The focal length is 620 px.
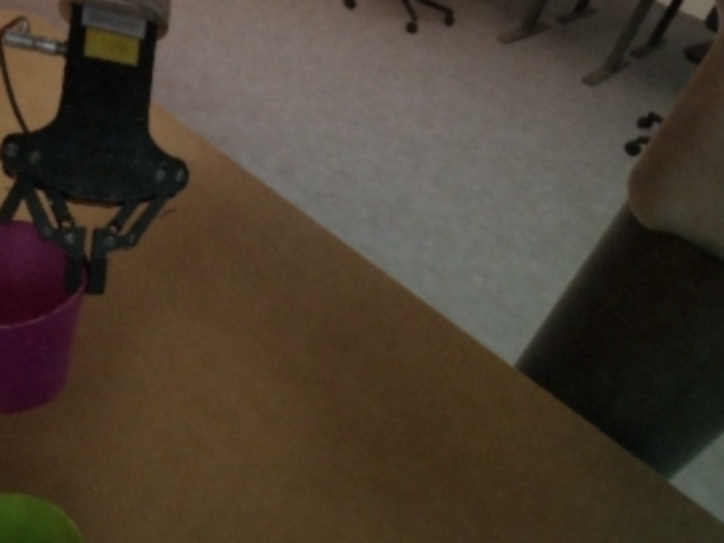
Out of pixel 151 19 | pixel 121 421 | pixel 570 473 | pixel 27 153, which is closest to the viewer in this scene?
pixel 27 153

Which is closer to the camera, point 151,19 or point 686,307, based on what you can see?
point 151,19

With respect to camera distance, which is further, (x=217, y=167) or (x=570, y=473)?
(x=217, y=167)

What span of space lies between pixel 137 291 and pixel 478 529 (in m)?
0.292

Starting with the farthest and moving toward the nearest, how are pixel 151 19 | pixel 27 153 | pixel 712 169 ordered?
1. pixel 712 169
2. pixel 151 19
3. pixel 27 153

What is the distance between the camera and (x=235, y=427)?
0.409 meters

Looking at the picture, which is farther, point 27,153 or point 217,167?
point 217,167

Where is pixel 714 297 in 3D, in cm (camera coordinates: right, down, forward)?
(24.1, 1.6, 45.6)

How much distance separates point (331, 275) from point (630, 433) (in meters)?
0.279

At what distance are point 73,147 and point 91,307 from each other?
189 mm

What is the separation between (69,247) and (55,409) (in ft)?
0.467

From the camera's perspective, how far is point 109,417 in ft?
1.268

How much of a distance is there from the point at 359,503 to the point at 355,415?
0.064 meters

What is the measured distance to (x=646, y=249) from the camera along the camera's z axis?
19.05 inches

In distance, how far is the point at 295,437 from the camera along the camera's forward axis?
41.7 cm

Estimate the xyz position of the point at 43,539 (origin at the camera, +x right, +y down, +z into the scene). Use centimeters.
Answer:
(-14.5, 12.1, 27.6)

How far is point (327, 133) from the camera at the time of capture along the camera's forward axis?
219.4 centimetres

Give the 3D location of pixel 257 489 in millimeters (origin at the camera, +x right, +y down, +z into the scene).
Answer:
(-66, 133, 383)

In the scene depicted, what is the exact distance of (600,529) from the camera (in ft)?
1.435

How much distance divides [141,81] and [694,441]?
20.08 inches

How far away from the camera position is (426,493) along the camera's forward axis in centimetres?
41.7

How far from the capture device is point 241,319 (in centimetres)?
47.8

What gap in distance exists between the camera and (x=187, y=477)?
0.375 m
